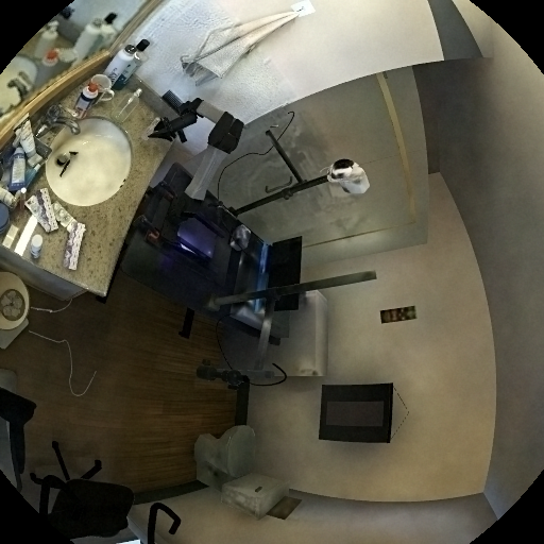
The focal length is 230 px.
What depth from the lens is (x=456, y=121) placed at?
1.07 meters

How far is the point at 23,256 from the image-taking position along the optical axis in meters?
0.38

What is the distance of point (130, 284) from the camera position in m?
1.50

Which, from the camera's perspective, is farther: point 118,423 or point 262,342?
point 118,423

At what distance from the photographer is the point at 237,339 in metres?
2.14

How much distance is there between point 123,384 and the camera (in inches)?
50.08

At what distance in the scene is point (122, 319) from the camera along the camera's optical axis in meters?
1.40

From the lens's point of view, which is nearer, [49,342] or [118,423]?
[49,342]

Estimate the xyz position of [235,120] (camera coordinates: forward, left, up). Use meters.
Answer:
(0.689, 0.129, 0.534)

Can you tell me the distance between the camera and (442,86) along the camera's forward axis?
987mm

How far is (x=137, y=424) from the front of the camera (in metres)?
1.25

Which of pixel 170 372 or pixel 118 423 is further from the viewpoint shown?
pixel 170 372

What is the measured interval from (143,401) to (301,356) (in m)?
1.29

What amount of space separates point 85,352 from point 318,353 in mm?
1709

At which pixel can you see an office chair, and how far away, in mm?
[126,490], 654 mm

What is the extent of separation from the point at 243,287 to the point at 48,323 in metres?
1.26

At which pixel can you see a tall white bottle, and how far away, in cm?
(118,60), 45.0 cm

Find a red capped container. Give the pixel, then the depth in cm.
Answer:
(83, 99), 43.9 cm

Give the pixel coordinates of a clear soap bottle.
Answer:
(130, 104)

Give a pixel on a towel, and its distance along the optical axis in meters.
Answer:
(224, 54), 0.574 meters

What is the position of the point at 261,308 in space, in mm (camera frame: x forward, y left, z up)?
(1122, 49, -179)

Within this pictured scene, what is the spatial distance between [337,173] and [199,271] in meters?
0.73
